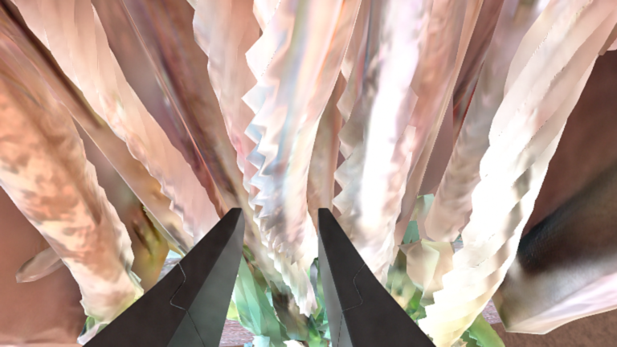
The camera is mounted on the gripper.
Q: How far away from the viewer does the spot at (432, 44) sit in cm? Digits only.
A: 7.5
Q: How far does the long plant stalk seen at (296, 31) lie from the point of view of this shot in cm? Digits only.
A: 6.0
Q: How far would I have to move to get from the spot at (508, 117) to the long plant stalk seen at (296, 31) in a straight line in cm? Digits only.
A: 6.4
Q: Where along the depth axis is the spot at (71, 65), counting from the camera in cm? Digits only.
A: 8.8
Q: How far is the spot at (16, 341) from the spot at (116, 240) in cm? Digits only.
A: 7.2
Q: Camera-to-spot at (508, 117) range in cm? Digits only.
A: 9.4
